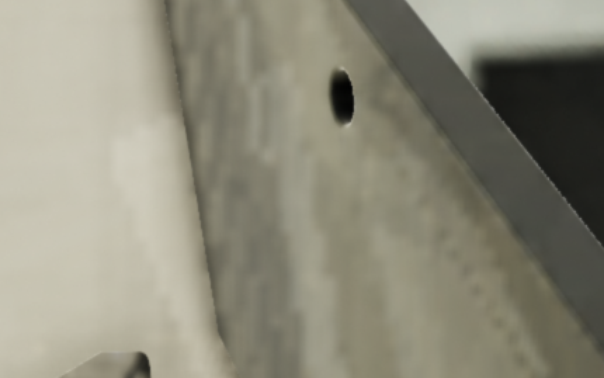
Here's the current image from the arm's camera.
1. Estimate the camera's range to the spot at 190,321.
About 0.149 m
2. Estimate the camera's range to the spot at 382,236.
About 0.103 m
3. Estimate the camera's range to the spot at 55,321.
About 0.143 m
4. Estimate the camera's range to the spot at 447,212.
About 0.092 m
